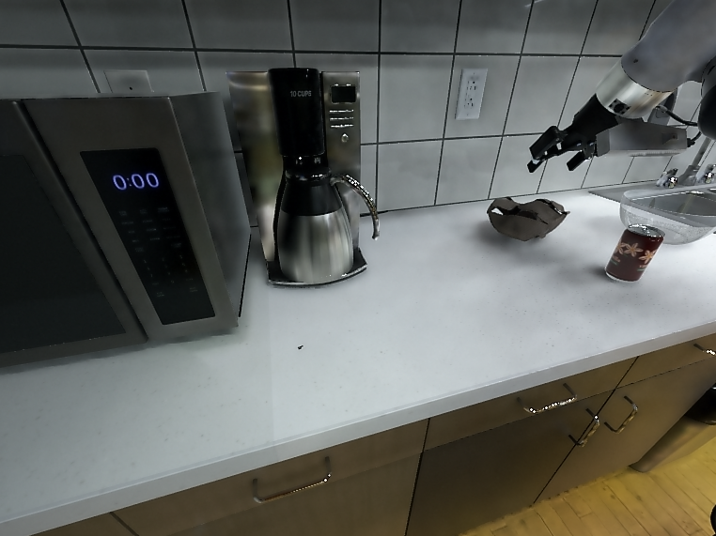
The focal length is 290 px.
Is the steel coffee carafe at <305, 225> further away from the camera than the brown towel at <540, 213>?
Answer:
no
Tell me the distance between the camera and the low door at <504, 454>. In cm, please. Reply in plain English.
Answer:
The low door at <504, 454> lies at roughly 62.1 cm from the camera.
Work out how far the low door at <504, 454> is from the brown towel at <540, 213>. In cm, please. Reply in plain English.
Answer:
Going straight from the low door at <504, 454> to the brown towel at <540, 213> covers 53.2 cm.
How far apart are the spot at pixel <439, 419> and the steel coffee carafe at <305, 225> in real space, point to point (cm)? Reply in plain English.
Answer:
A string stretched from the spot at pixel <439, 419> to the steel coffee carafe at <305, 225> would measure 38.6 cm.
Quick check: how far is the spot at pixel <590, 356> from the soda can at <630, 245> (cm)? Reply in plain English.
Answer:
Measured in 3D, the distance from the spot at pixel <590, 356> to the soda can at <630, 245> is 27.1 cm.
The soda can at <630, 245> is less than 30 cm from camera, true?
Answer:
no
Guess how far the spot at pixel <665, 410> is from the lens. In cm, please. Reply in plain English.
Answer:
The distance from the camera to the spot at pixel <665, 410> is 78.1 cm.
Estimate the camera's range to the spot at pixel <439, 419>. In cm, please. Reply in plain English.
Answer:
The spot at pixel <439, 419> sits 46.4 cm from the camera.
